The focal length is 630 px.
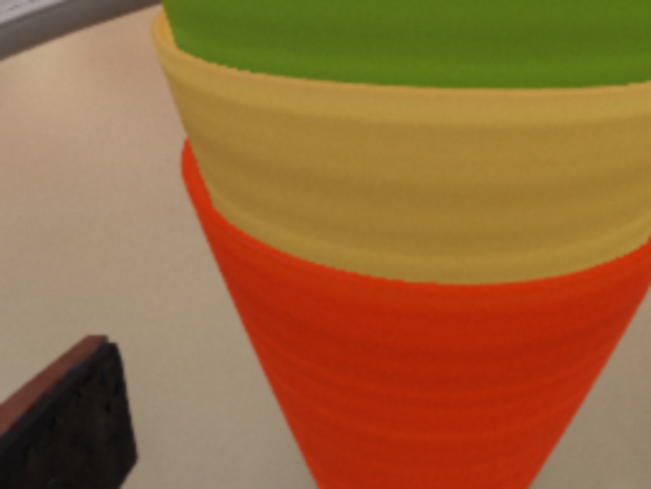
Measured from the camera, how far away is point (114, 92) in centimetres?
33.1

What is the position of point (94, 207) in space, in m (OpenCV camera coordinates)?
(-0.090, -0.016, 0.237)

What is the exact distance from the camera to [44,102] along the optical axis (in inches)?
13.19

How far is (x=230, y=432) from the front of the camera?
0.149 metres

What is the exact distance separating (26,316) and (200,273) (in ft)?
0.196

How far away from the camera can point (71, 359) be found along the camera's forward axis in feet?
0.293

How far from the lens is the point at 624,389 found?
0.149 metres

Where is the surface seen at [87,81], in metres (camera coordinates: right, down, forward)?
(-0.141, -0.098, 0.350)

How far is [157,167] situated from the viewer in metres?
0.256

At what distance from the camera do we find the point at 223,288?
0.630 ft

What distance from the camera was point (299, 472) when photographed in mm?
138
